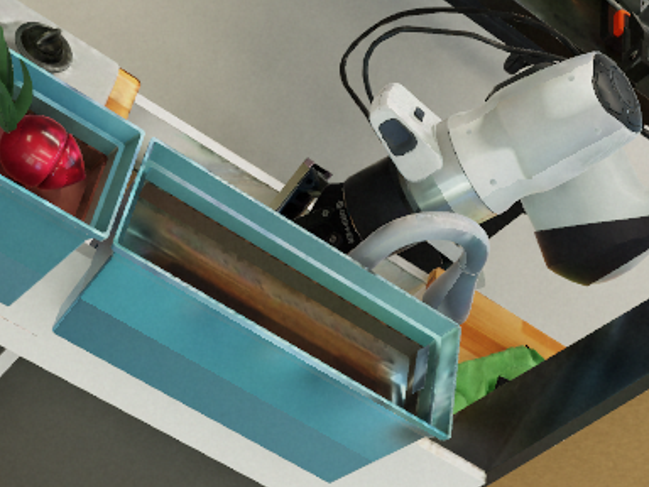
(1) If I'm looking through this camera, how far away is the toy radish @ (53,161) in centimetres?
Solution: 79.4 cm
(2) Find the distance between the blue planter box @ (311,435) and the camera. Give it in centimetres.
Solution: 90.1 cm
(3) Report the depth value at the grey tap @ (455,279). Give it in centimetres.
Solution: 96.1 cm
